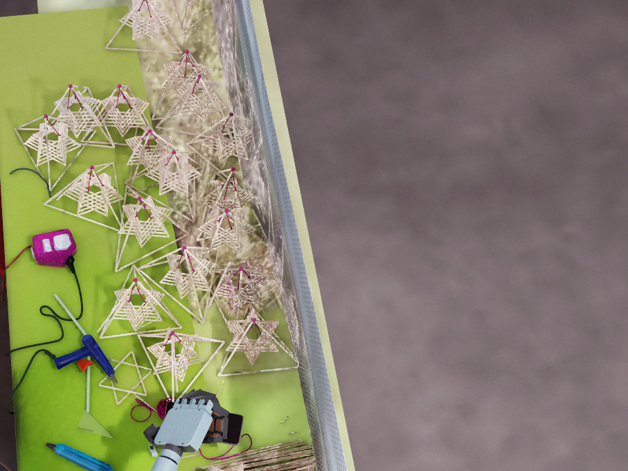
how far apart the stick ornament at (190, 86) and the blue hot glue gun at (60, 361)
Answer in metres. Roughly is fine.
0.7 m
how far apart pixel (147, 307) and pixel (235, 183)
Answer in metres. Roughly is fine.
0.4 m
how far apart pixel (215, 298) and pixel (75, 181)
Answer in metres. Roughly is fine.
0.4 m
